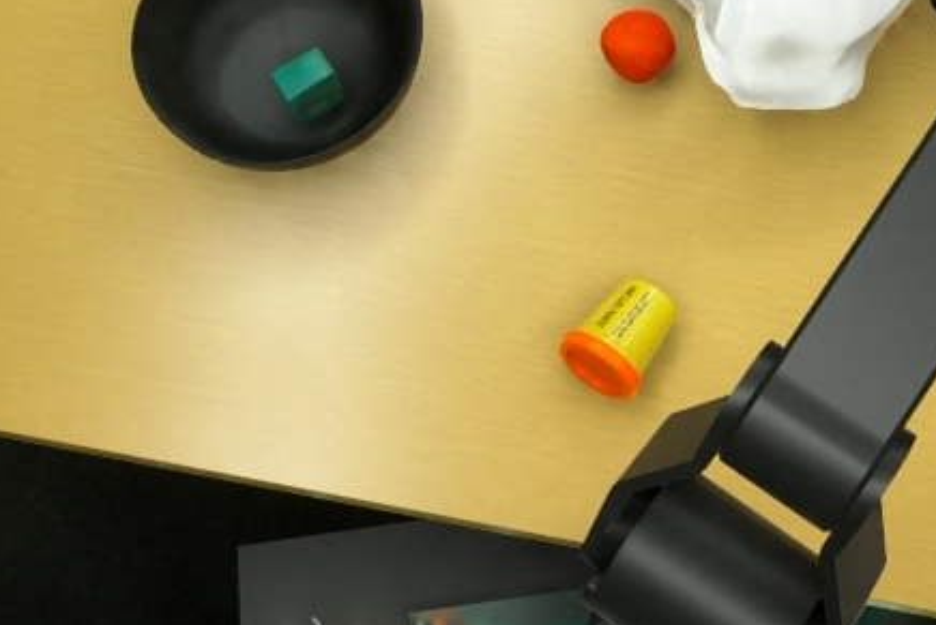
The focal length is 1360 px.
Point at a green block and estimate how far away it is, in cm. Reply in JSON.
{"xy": [310, 78], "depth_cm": 81.4}
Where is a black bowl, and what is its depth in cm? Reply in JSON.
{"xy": [252, 20], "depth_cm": 86.2}
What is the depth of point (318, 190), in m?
0.83
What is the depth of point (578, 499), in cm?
76.7
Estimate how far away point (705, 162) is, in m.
0.84
